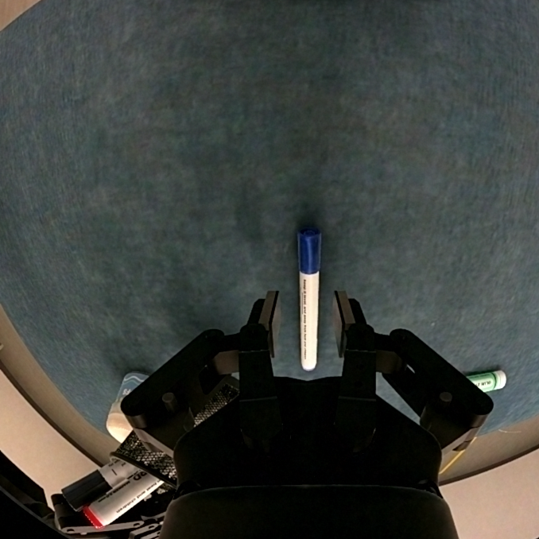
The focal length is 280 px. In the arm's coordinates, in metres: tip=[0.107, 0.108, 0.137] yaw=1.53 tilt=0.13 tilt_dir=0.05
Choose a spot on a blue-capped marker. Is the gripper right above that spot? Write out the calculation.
Blue-capped marker: at (308, 285)
Going straight down, the gripper lands at: (305, 268)
Offset right in the image ≈ 0.002 m
Offset up in the image ≈ -0.014 m
Image right, in the arm's axes = (cos(yaw), sin(yaw)) = (cos(1.53), sin(1.53)) = (0.041, 0.999)
Image up, in the arm's axes = (-sin(yaw), cos(yaw)) = (-0.999, 0.041)
Move = offset right × image right + offset up × image up = 0.002 × (0.041, 0.999) + (-0.014) × (-0.999, 0.041) = (0.014, 0.001) m
New position = tip + move = (0.107, 0.108) + (0.014, 0.001) = (0.121, 0.109) m
Distance to move = √(0.014² + 0.001²) = 0.014 m
Lined up (within 0.02 m)? 0.014 < 0.02, so yes
